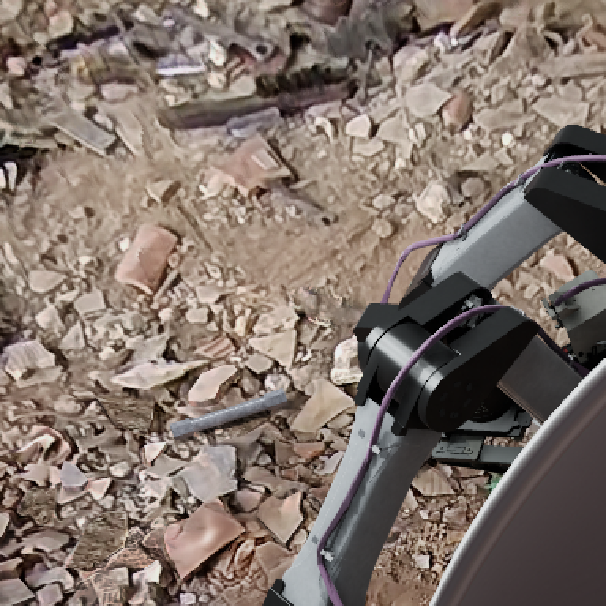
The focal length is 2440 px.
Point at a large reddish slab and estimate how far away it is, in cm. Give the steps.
Position in the image: (187, 538)
Endpoints: (170, 558), (230, 512)
Span in the image = √((230 − 170)² + (558 − 512)²) = 76 px
Actual span ≈ 7.8 cm
Depth = focal length × actual span / span in the image = 2440 × 7.8 / 76 = 250.4 cm
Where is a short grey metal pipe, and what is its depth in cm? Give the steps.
Position in the image: (261, 404)
Endpoints: (172, 432), (285, 396)
Span in the image = √((285 − 172)² + (432 − 396)²) = 119 px
Actual span ≈ 12.8 cm
Depth = focal length × actual span / span in the image = 2440 × 12.8 / 119 = 262.5 cm
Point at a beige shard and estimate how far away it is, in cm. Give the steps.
Position in the image: (281, 513)
Endpoints: (269, 530), (302, 498)
Span in the image = √((302 − 269)² + (530 − 498)²) = 46 px
Actual span ≈ 4.8 cm
Depth = focal length × actual span / span in the image = 2440 × 4.8 / 46 = 254.6 cm
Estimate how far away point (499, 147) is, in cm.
288.1
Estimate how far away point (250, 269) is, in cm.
280.6
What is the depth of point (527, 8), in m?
3.120
